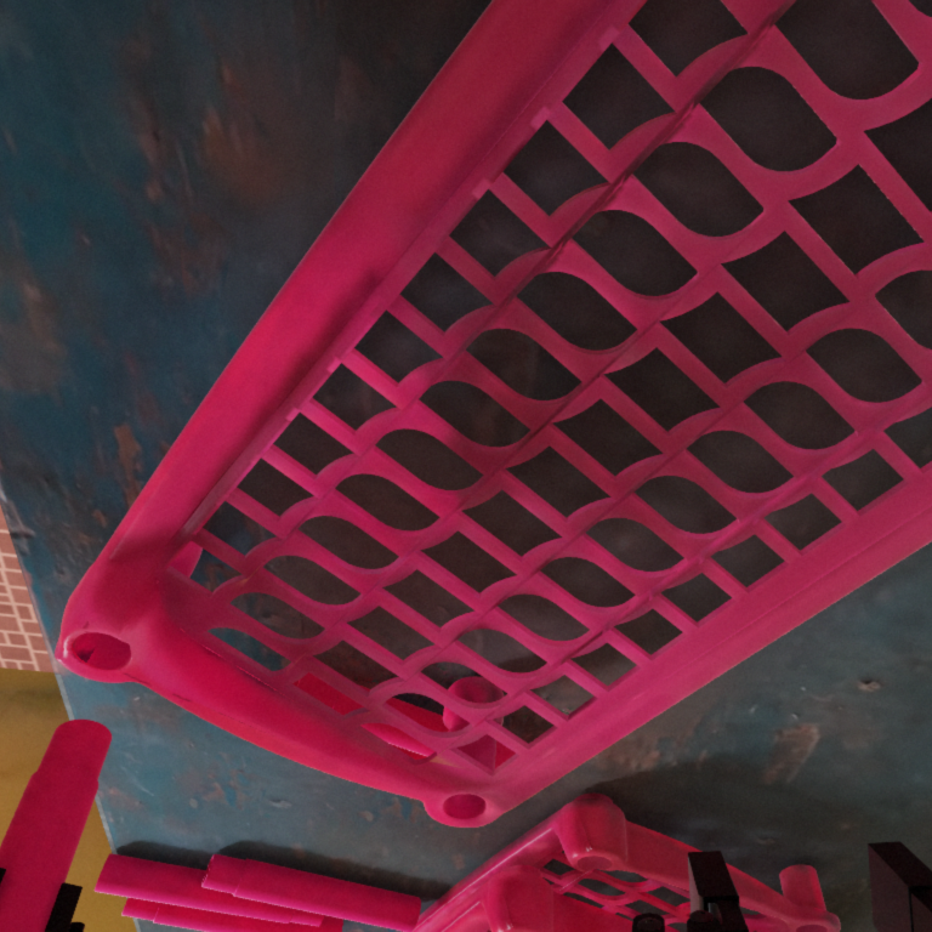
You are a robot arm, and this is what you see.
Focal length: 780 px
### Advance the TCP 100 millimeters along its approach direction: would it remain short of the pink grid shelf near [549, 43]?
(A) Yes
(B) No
B

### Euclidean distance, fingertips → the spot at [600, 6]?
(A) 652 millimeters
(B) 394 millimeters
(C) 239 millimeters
C

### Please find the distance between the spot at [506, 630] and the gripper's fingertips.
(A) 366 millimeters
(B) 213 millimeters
B

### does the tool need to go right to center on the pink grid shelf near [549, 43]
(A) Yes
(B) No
B

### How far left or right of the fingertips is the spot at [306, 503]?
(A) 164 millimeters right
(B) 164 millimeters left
B

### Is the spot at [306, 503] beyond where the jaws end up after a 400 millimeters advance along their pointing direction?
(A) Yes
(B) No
B

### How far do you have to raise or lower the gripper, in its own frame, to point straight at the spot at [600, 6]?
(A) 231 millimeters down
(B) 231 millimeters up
B

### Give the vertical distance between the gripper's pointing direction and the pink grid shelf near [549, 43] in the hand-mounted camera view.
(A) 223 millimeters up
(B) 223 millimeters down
A

